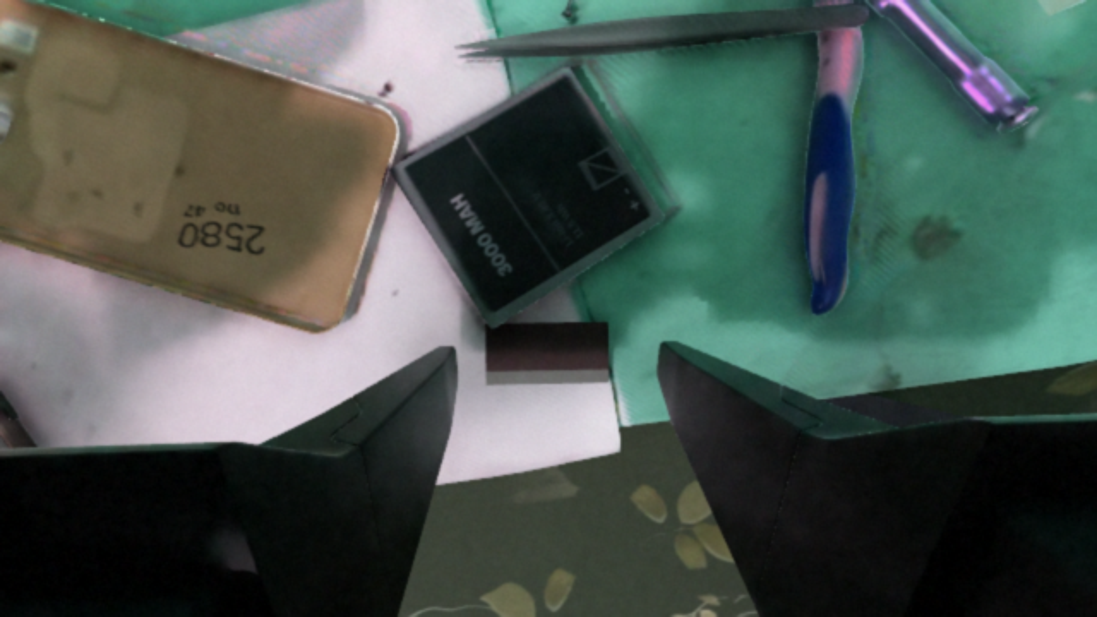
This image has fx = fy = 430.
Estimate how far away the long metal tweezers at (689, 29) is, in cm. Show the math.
True span ≈ 13.4 cm
Opposite edges: (473, 51), (868, 12)
Span in pixels = √((868 − 473)² + (51 − 12)²) = 397 px
Depth = focal length × true span ÷ span in pixels = 430 × 13.4 ÷ 397 = 14.5 cm
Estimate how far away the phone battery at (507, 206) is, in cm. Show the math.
True span ≈ 7.2 cm
Opposite edges: (439, 250), (615, 138)
Span in pixels = √((615 − 439)² + (250 − 138)²) = 209 px
Depth = focal length × true span ÷ span in pixels = 430 × 7.2 ÷ 209 = 14.8 cm
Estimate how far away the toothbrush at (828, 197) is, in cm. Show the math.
True span ≈ 9.8 cm
Opposite edges: (822, 315), (839, 29)
Span in pixels = √((839 − 822)² + (315 − 29)²) = 287 px
Depth = focal length × true span ÷ span in pixels = 430 × 9.8 ÷ 287 = 14.7 cm
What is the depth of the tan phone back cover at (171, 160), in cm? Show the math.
True span ≈ 8.2 cm
Opposite edges: (134, 281), (206, 51)
Span in pixels = √((206 − 134)² + (281 − 51)²) = 241 px
Depth = focal length × true span ÷ span in pixels = 430 × 8.2 ÷ 241 = 14.6 cm
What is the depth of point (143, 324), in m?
0.146
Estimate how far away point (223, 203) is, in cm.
14.6
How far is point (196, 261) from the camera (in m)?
0.145
